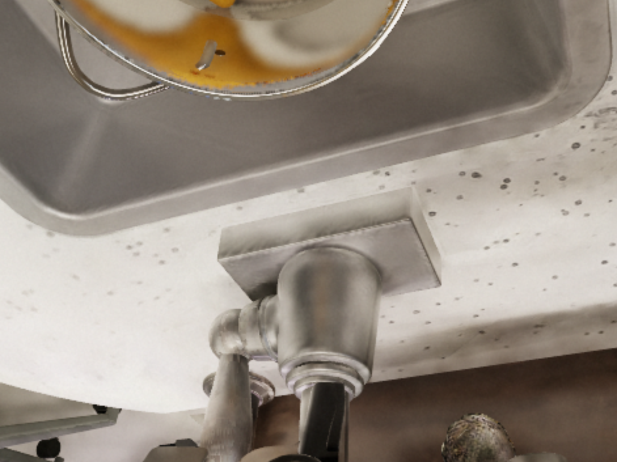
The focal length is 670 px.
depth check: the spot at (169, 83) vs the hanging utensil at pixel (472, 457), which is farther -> the hanging utensil at pixel (472, 457)
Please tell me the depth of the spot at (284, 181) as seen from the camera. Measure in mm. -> about 278 mm
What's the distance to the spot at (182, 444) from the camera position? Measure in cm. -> about 192.1 cm
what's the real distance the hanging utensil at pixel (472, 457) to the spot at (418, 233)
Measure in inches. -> about 4.5 in
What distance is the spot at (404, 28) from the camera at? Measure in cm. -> about 28.7 cm
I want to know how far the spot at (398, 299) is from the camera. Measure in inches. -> about 13.4 in
